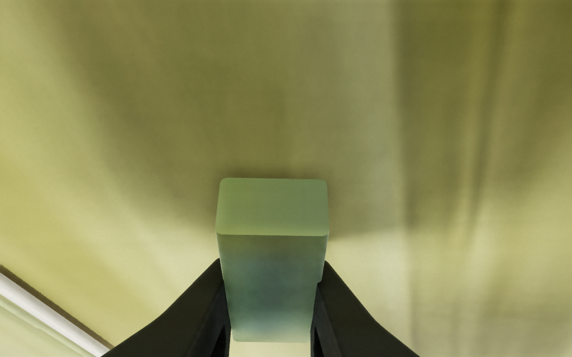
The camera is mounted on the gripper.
> How far forward until the jaws are level with the white wire rack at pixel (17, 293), in inches?
About 0.8 inches, forward only.
> distance left right from fingers to the white wire rack, in inches?
Around 2.9 inches left.
> Which way in the onboard image, up or down, gets the tool pointing at the white wire rack?
Shift down.
